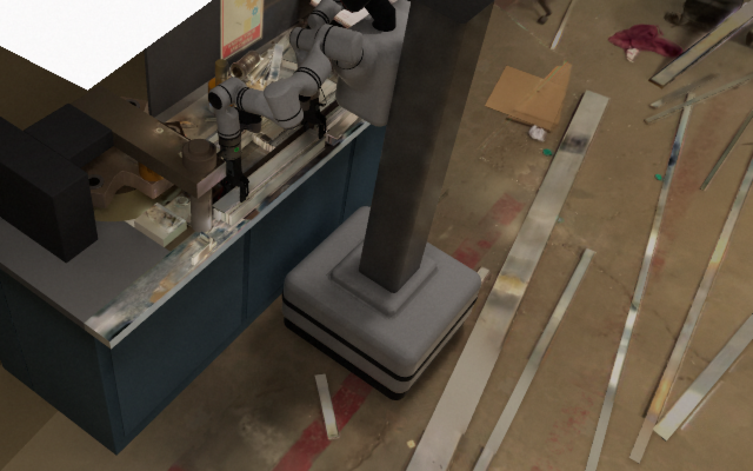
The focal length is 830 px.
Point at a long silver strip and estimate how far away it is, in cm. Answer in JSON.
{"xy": [664, 386], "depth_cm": 311.6}
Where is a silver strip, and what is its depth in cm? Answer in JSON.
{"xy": [439, 451], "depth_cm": 280.2}
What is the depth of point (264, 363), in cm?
294.6
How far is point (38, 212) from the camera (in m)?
2.05
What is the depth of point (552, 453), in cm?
286.9
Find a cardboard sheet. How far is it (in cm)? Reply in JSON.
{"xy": [526, 93], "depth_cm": 420.5}
